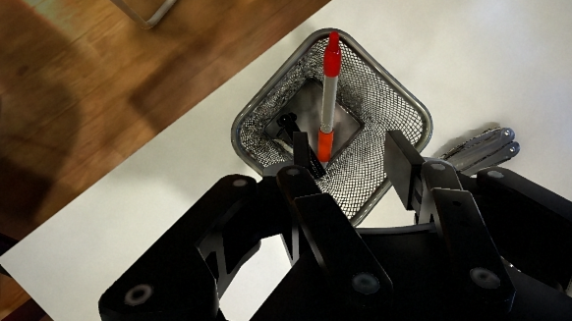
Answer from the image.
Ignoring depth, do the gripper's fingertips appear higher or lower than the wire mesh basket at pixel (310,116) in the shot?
In the shot, the gripper's fingertips appear lower than the wire mesh basket at pixel (310,116).
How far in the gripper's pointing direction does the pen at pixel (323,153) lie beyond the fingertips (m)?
I'd say 0.104 m.
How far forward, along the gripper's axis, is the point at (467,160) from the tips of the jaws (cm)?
Approx. 11.8 cm.
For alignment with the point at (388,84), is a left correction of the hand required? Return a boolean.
False
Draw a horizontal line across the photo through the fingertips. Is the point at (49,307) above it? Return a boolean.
False.
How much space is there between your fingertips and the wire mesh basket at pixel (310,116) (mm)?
It measures 145 mm.
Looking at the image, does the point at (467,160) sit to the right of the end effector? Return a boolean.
True
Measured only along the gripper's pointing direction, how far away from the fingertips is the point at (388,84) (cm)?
About 5.1 cm, forward only.
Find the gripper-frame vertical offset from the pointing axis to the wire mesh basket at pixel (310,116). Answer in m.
Move the gripper 0.033 m down.
